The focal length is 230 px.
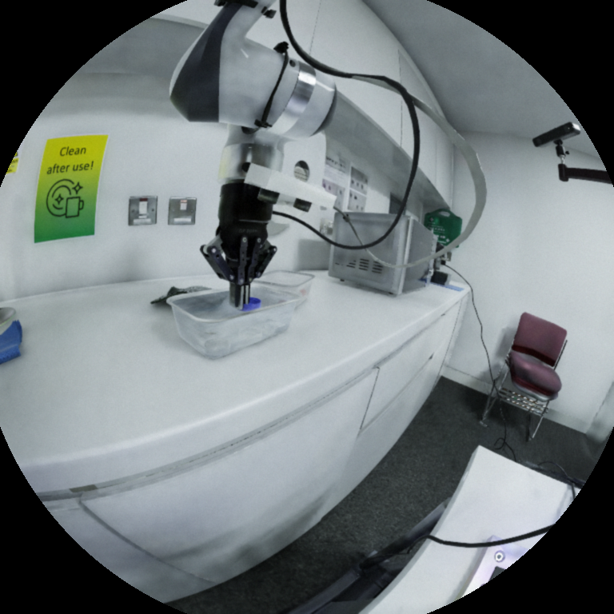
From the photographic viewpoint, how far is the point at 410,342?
499mm

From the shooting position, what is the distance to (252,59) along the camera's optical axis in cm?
10.6

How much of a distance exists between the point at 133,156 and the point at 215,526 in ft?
2.700

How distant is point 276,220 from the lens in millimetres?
730

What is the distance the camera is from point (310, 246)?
0.969 meters

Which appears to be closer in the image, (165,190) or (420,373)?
(165,190)

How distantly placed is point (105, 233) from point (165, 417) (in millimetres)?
584

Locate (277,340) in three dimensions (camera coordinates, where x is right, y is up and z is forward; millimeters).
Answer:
(-40, -45, 305)

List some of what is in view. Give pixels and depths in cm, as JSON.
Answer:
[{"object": "clear plastic container", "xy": [216, 316], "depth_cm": 32.4}, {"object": "drawer", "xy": [388, 379], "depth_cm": 43.7}, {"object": "white cabinet panel", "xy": [277, 500], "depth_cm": 28.0}]

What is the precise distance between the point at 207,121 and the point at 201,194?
507 mm

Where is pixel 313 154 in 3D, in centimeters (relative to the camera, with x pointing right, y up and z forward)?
(2.4, 52.9, 66.7)

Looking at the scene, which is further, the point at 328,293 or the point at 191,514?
the point at 328,293

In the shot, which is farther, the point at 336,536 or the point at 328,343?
the point at 336,536

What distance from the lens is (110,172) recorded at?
1.200 ft

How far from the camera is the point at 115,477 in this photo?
0.094 metres

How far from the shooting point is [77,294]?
0.360 m

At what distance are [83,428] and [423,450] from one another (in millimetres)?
1486

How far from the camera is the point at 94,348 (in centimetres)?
19.6
